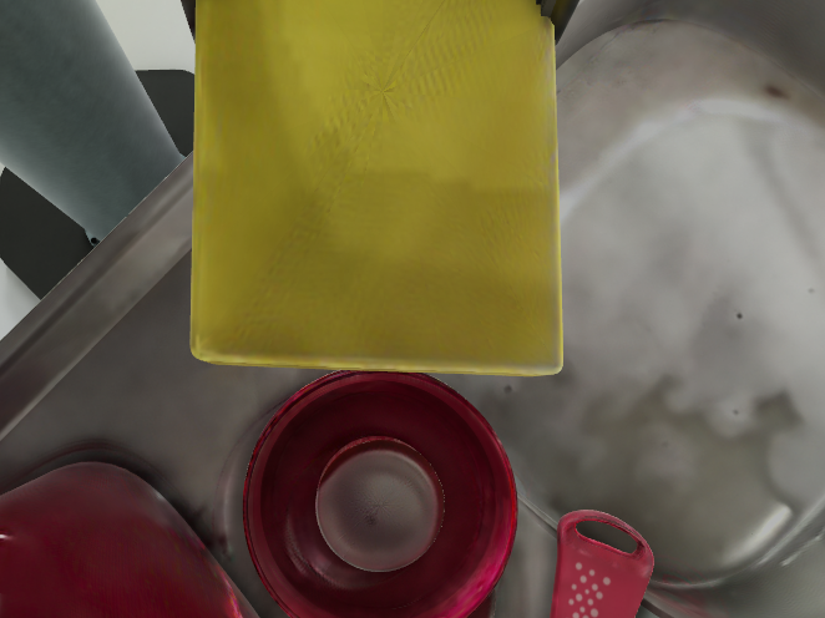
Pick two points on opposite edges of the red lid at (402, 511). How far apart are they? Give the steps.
Actual span ≈ 12.9 cm
Opposite edges: (243, 509), (518, 513)
Span in pixels = √((518 − 243)² + (513 − 509)²) = 275 px
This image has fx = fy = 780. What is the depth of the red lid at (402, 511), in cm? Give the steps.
Distance = focal length × actual span / span in pixels = 780 × 12.9 / 275 = 36.6 cm
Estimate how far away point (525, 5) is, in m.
0.16
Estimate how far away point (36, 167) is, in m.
0.78
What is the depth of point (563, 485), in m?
0.49
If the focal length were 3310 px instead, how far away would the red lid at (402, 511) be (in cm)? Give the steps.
Distance = focal length × actual span / span in pixels = 3310 × 12.9 / 275 = 155.3 cm
